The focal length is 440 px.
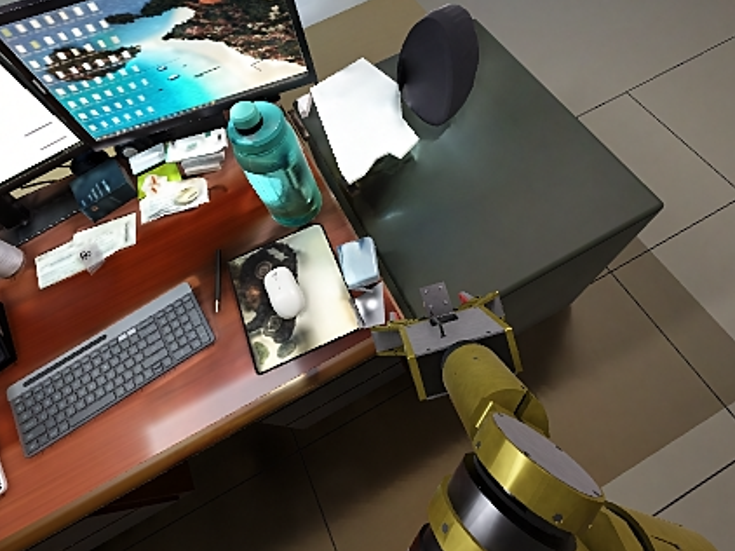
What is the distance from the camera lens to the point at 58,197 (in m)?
1.00

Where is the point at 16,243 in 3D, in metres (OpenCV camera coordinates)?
(-0.770, -0.077, 0.965)

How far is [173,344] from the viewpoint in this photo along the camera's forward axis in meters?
0.83

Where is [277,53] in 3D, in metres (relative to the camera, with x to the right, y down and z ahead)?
(-0.186, -0.461, 0.849)

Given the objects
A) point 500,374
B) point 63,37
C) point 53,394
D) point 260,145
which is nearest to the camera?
point 500,374

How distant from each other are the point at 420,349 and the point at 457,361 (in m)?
0.05

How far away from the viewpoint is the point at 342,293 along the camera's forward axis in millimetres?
834

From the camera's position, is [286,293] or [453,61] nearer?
[286,293]

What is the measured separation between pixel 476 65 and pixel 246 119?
26.58 inches

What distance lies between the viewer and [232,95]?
35.59 inches

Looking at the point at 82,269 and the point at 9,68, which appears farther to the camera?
the point at 82,269

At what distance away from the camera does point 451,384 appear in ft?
1.07

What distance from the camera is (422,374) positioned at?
38.1cm

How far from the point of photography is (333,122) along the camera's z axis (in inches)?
38.52

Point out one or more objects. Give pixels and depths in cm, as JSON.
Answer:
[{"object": "white computer mouse", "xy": [286, 307], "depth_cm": 81.1}, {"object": "dark grey keyboard", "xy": [140, 354], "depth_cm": 83.2}, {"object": "dark rounded disc", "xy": [422, 77], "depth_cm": 96.1}]

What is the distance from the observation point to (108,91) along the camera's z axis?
32.44 inches

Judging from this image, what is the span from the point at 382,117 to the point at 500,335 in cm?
73.0

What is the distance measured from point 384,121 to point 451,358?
29.45 inches
